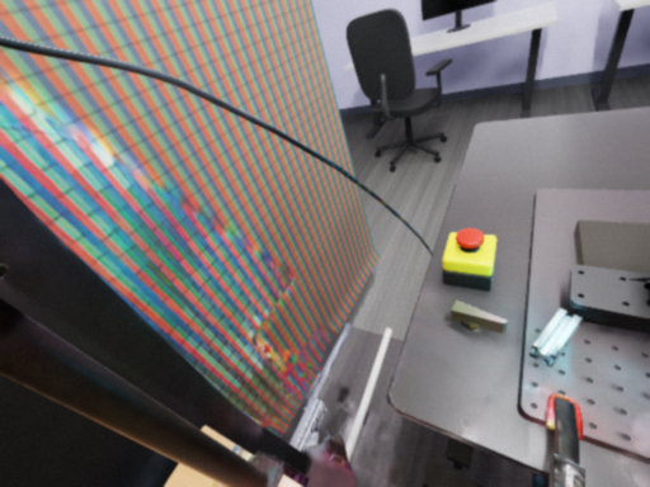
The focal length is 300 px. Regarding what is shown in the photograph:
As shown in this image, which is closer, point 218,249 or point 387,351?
point 218,249

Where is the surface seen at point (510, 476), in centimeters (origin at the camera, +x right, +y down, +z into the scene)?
(58.0, 72.6, 92.3)

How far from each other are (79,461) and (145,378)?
0.103 m

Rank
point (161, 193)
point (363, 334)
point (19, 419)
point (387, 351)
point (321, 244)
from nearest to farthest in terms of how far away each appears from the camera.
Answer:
point (19, 419) → point (161, 193) → point (321, 244) → point (387, 351) → point (363, 334)

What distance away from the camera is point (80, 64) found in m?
0.472

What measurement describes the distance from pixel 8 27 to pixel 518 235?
0.848 meters

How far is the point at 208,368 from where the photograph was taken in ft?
2.492

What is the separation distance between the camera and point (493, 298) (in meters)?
0.464

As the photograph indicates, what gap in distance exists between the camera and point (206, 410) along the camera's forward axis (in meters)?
0.571

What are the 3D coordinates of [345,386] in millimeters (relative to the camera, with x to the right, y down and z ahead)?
(90, 616, 1278)

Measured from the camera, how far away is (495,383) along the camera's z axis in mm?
376

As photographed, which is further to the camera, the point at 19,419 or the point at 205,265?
the point at 205,265

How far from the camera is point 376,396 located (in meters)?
1.212

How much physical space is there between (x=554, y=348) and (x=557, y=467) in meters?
0.130

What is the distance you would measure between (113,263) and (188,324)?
0.222 meters

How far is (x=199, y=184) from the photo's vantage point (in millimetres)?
673

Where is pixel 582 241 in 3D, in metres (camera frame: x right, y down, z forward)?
(0.388, -0.003, 0.447)

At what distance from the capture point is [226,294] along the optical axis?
2.535 feet

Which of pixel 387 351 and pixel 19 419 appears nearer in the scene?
pixel 19 419

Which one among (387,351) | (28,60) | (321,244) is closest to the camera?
(28,60)

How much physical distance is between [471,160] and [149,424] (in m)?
0.836

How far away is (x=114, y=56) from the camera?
0.509 metres

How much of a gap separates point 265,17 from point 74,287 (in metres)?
0.792
